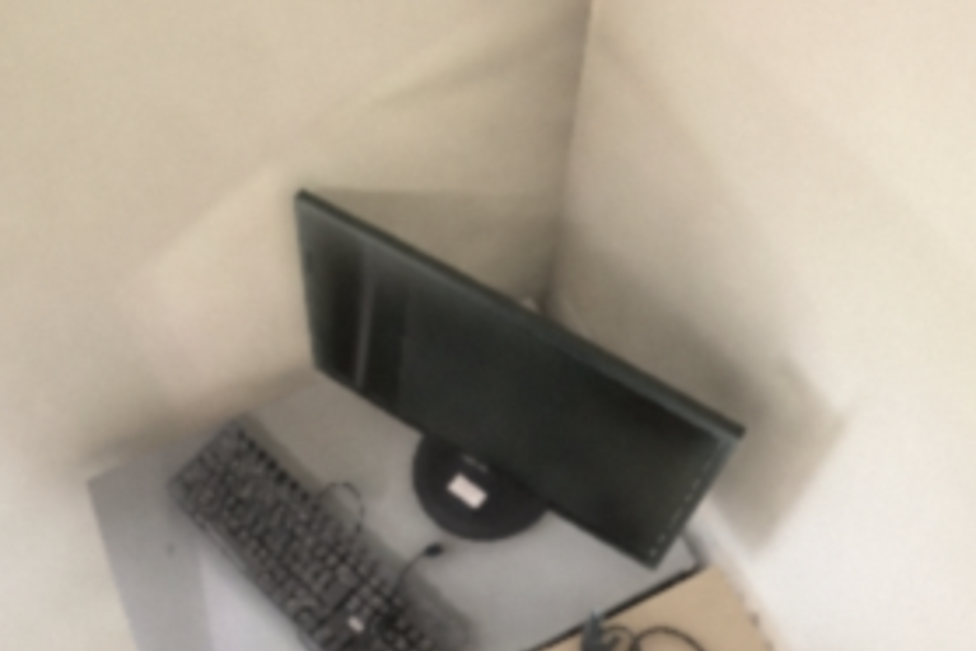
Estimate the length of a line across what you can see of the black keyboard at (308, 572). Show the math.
Actual size ≈ 14.0 cm
Endpoints: (275, 608), (349, 529)
Size in pixels = √((349 − 275)² + (608 − 529)²) = 108 px
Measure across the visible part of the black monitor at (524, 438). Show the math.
Actual size ≈ 51.4 cm
Endpoints: (307, 322), (685, 525)
Size in pixels = √((685 − 307)² + (525 − 322)²) = 429 px
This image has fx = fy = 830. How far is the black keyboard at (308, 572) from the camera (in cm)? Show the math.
Depth = focal length × actual size ÷ size in pixels = 830 × 14.0 ÷ 108 = 107.6 cm
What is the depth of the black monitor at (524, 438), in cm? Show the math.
Depth = focal length × actual size ÷ size in pixels = 830 × 51.4 ÷ 429 = 99.4 cm
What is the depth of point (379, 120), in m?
0.832
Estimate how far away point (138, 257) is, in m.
0.819
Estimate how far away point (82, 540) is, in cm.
123.0
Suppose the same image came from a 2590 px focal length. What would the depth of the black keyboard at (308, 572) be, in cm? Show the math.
Depth = focal length × actual size ÷ size in pixels = 2590 × 14.0 ÷ 108 = 335.7 cm
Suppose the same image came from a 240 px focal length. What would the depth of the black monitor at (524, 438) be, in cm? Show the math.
Depth = focal length × actual size ÷ size in pixels = 240 × 51.4 ÷ 429 = 28.8 cm
